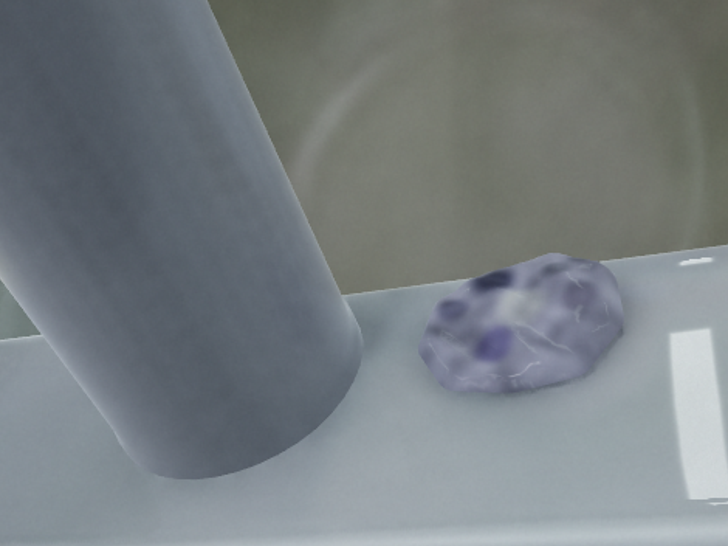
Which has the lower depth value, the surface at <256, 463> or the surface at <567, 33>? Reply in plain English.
Of the surface at <256, 463> and the surface at <567, 33>, the shallower in depth is the surface at <256, 463>.
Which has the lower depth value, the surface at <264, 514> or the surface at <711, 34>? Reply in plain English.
Of the surface at <264, 514> and the surface at <711, 34>, the shallower in depth is the surface at <264, 514>.
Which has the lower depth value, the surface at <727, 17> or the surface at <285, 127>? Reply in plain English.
Of the surface at <727, 17> and the surface at <285, 127>, the shallower in depth is the surface at <727, 17>.
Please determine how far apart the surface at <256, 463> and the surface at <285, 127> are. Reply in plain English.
The distance of the surface at <256, 463> from the surface at <285, 127> is about 324 mm.
